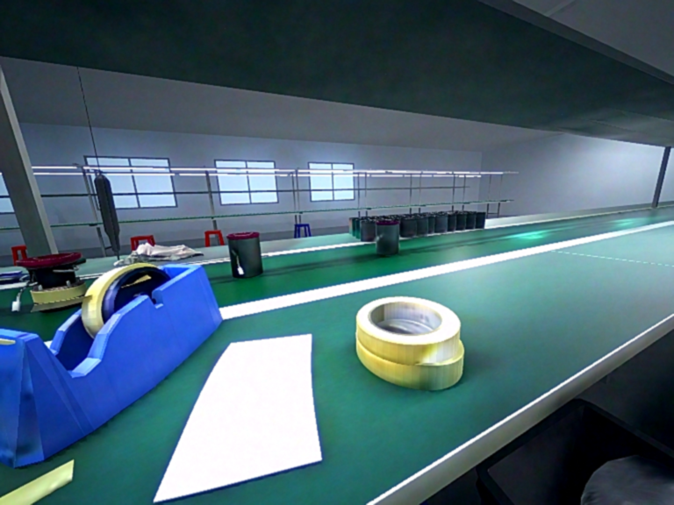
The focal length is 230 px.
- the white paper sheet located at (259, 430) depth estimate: 175 mm
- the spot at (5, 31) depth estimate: 456 mm
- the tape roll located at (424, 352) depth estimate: 199 mm
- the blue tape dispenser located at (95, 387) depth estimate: 187 mm
